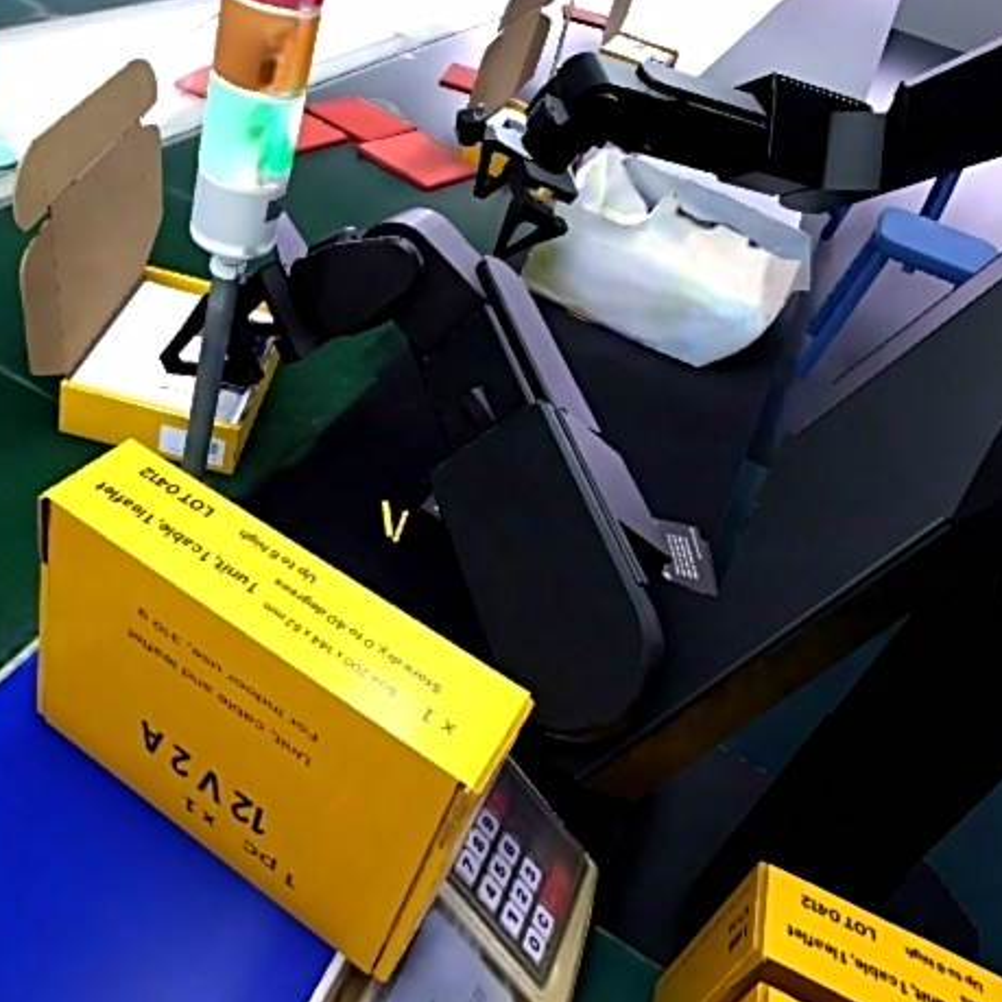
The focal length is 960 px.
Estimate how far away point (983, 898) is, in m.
1.51
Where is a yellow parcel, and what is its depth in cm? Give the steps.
Pixel: (254, 671)
Edge pixels: (41, 573), (462, 842)
Size in the image = sqrt((462 - 41)**2 + (842 - 573)**2) = 500 px
Real size ~ 20.1 cm
Distance from the camera = focal length * real size / size in the image = 960 * 20.1 / 500 = 38.6 cm
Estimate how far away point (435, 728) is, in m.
0.33
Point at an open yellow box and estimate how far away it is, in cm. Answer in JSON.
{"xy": [88, 291], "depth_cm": 77.1}
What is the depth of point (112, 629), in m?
0.40
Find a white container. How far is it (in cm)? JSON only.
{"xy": [688, 295], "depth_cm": 107.7}
